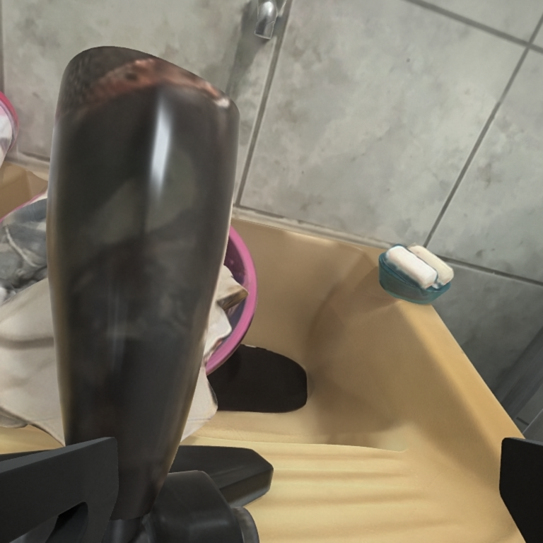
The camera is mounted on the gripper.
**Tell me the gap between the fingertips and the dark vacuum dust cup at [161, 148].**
About 14.3 cm from the dark vacuum dust cup at [161, 148].

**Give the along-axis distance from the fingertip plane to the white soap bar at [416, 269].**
Looks like 39.1 cm.

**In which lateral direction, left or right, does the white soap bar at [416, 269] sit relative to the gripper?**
Easy: right.

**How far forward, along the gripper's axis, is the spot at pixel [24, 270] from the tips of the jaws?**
About 23.1 cm along the axis.

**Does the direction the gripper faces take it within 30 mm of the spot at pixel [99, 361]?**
No

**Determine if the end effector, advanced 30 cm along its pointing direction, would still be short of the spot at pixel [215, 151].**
No

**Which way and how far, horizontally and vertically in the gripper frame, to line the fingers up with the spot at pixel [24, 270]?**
Aligning the claw with the spot at pixel [24, 270] in gripper coordinates takes 21.3 cm left and 2.5 cm up.

